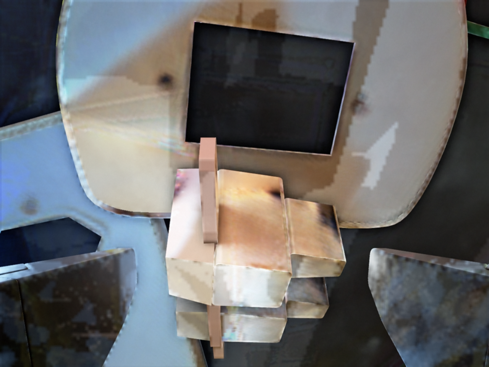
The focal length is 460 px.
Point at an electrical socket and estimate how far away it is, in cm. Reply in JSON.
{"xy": [221, 258], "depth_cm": 11.3}
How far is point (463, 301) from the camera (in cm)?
7.8
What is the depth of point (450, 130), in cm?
14.5
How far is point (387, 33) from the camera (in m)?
0.135
